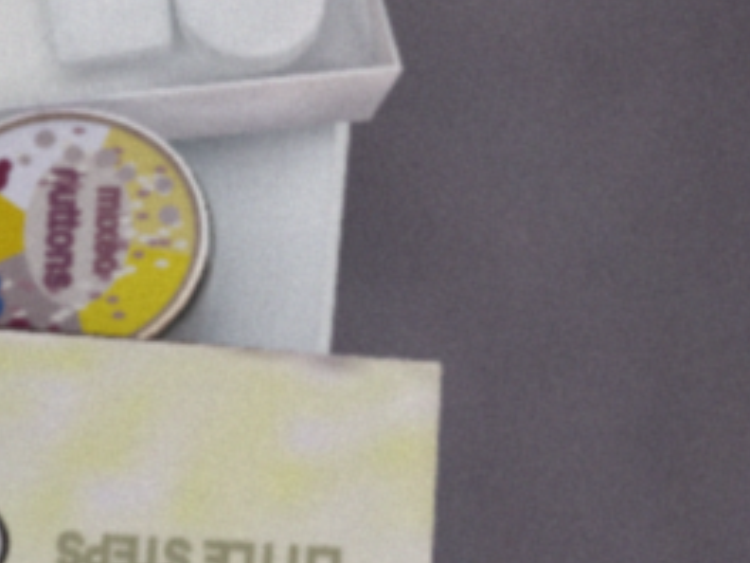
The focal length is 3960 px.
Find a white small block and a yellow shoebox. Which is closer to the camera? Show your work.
White small block: pixel (126, 21), depth: about 151.9 cm
Yellow shoebox: pixel (294, 553), depth: about 137.7 cm
Compare the depths: 137.7 < 151.9
Closer to the camera: yellow shoebox
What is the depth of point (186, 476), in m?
1.386
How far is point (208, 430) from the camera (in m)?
1.393
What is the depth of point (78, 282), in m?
1.457
